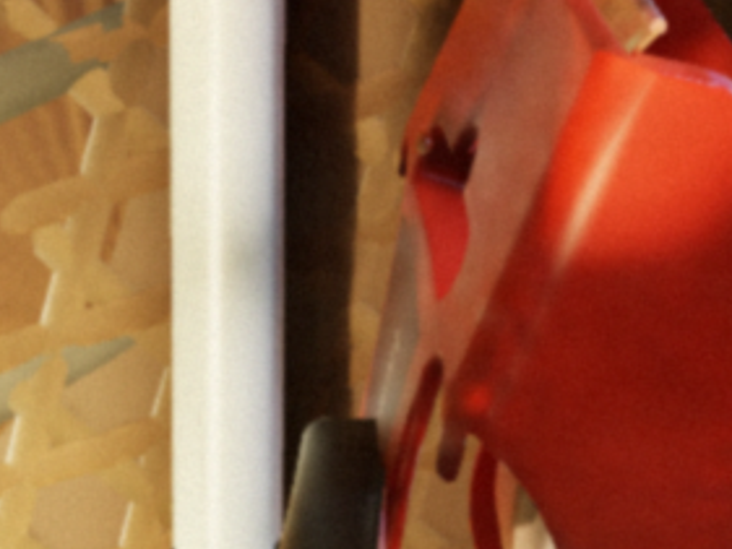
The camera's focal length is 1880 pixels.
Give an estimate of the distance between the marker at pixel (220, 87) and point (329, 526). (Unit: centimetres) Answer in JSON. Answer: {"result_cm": 4.8}
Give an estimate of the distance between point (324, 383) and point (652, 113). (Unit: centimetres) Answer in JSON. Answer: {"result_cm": 8.8}
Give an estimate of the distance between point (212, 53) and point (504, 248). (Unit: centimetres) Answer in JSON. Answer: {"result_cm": 5.1}
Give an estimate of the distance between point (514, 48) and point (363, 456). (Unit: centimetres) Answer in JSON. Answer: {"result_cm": 3.5}
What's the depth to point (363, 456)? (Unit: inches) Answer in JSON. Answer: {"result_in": 6.1}
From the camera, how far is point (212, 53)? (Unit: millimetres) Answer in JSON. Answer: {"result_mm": 171}
